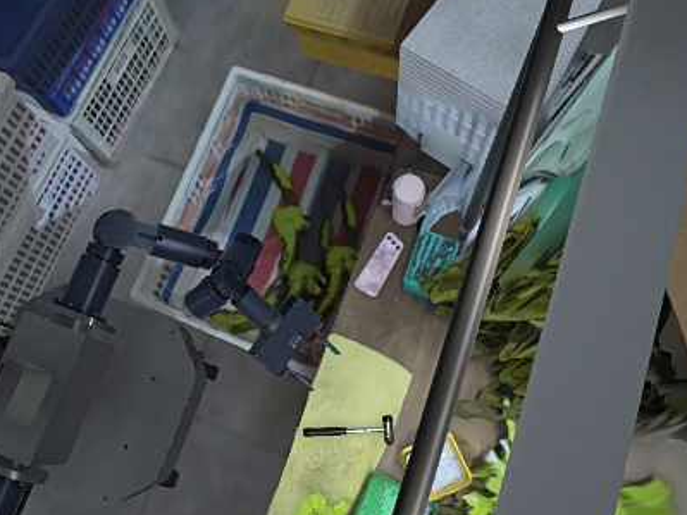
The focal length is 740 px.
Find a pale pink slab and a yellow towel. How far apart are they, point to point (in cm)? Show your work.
Pale pink slab: at (372, 279), depth ≈ 178.2 cm
Yellow towel: at (319, 460), depth ≈ 166.9 cm
Gap across the image ≈ 41.8 cm
Depth gap = 178.2 − 166.9 = 11.3 cm
Total distance = √(gap across the image² + depth gap²) = √(41.8² + 11.3²) = 43.3 cm
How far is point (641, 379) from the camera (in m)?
0.594
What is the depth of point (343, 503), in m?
1.609
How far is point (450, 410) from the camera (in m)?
0.727
